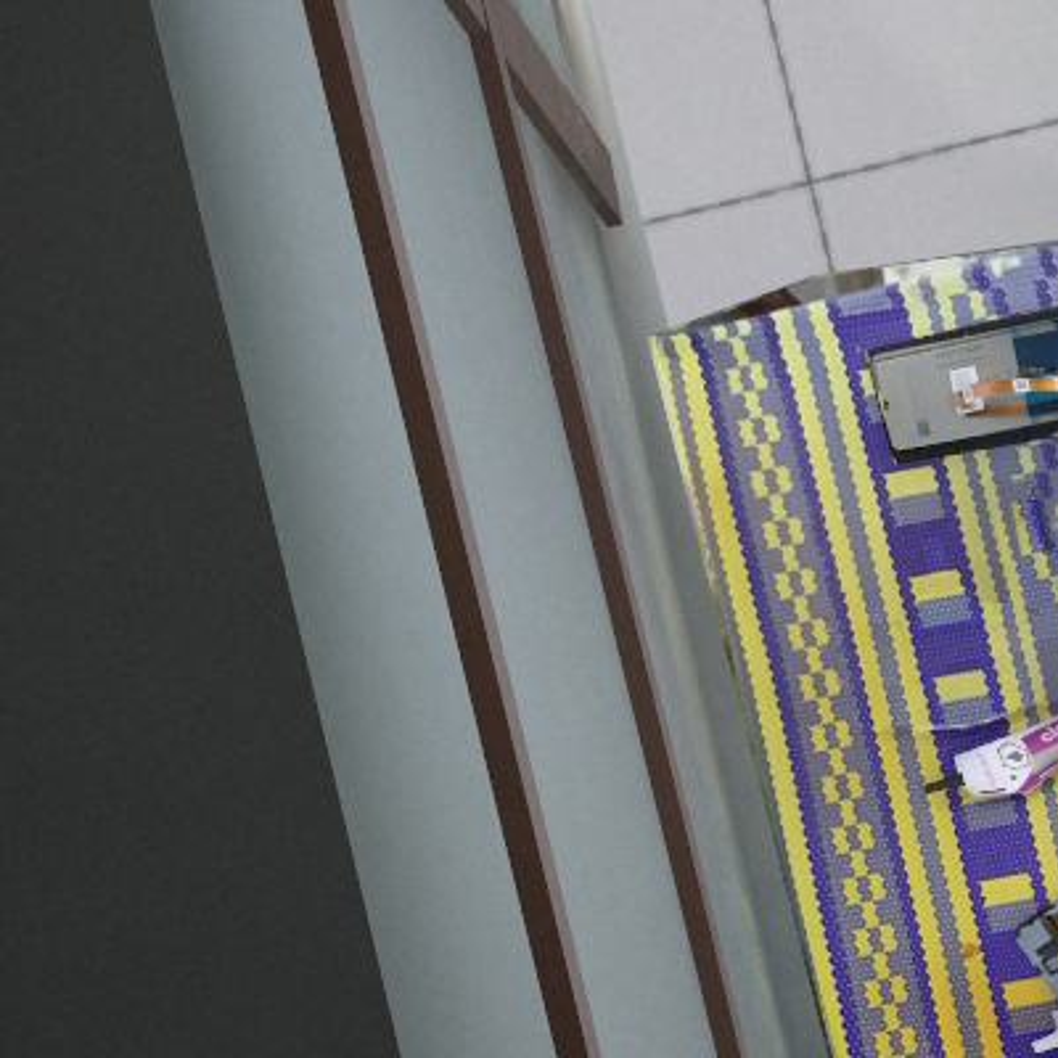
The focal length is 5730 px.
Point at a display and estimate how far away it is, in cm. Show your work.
Position in the image: (1001, 374)
Edges: (978, 341), (997, 430)
Apparent size = √((997 - 978)² + (430 - 341)²) = 91 px
True size ≈ 6.9 cm
Depth = focal length × true size / apparent size = 5730 × 6.9 / 91 = 434.5 cm
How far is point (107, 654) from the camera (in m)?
5.12
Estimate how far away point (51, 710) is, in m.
5.11
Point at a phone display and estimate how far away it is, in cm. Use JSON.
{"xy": [897, 350], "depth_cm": 431.6}
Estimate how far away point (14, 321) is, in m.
5.14
